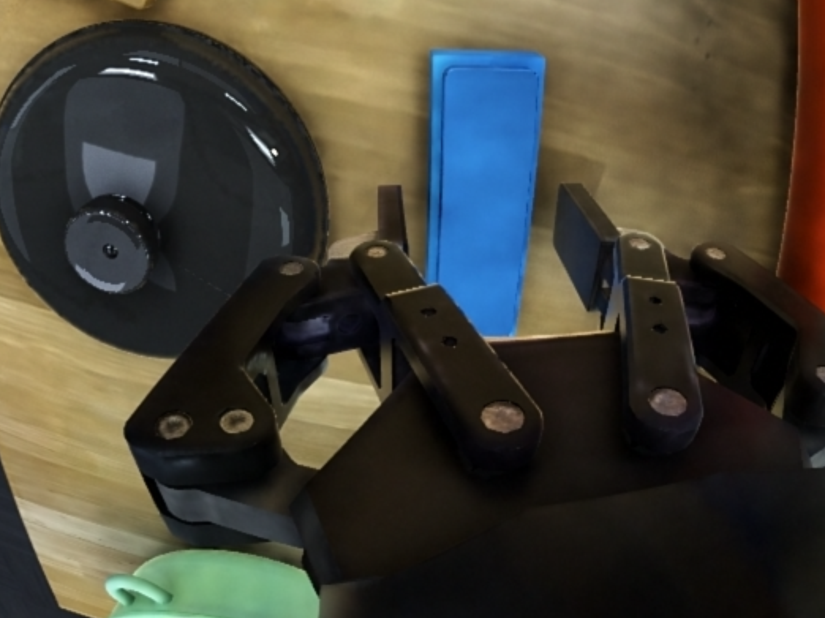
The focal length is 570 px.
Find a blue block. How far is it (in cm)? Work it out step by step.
Pixel: (467, 250)
Opposite edges: (428, 191), (534, 194)
Span in the image = √((534 - 428)² + (194 - 191)²) = 106 px
True span ≈ 3.2 cm
Depth = focal length × true span / span in the image = 570 × 3.2 / 106 = 17.2 cm
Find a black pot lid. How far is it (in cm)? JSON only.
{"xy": [160, 196], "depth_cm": 16.3}
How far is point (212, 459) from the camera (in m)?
0.077
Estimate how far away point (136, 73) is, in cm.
14.8
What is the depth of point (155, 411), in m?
0.083
